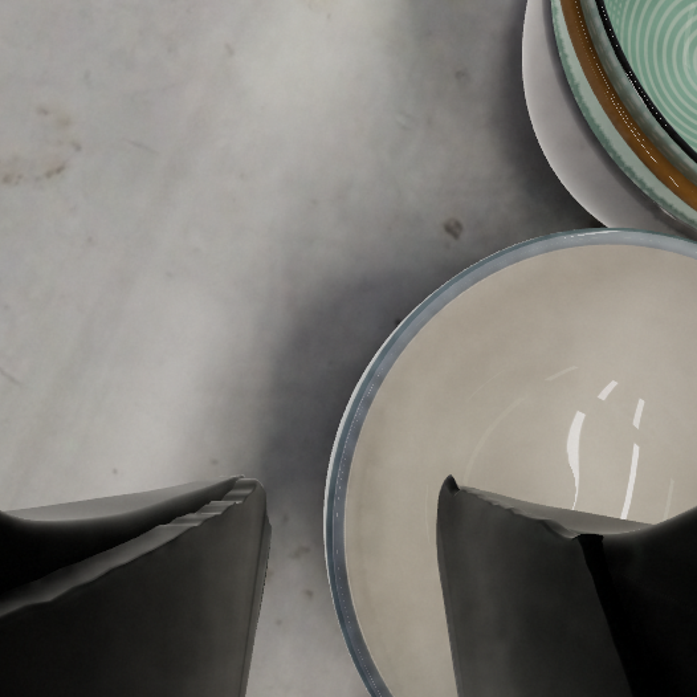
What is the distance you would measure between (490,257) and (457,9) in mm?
103

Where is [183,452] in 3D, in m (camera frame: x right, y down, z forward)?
(-0.043, 0.027, 0.185)

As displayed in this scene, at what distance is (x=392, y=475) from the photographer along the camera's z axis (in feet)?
0.57

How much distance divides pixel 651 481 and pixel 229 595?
0.436 ft

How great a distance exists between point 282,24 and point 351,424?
0.12 meters

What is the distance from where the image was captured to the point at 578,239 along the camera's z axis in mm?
137

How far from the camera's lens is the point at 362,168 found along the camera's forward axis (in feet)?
0.64

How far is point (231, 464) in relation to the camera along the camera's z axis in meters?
0.19

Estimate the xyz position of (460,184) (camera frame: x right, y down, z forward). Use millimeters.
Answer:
(31, -46, 198)

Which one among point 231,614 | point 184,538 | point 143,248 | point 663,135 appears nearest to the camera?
point 184,538

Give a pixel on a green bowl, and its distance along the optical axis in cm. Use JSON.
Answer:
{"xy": [668, 179], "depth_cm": 12.7}

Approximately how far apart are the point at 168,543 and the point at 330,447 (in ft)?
0.42

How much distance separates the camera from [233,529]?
9.2 cm

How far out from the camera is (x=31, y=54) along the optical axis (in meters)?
0.19

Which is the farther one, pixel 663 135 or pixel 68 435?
pixel 68 435

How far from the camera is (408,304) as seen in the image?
194 mm

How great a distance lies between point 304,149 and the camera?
0.636ft

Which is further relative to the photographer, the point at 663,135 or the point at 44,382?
the point at 44,382
